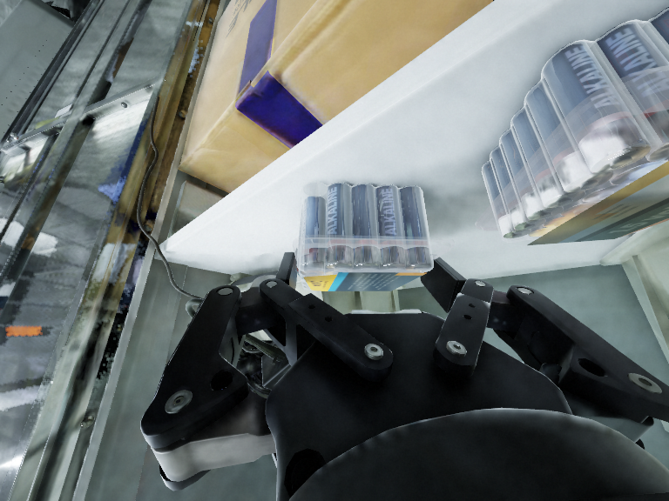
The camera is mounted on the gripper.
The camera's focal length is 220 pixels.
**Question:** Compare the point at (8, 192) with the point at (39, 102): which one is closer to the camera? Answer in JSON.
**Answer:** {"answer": "point at (8, 192)"}

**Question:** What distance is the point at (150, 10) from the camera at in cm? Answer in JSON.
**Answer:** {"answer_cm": 43.4}

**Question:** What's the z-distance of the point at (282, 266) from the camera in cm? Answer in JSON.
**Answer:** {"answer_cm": 12.3}

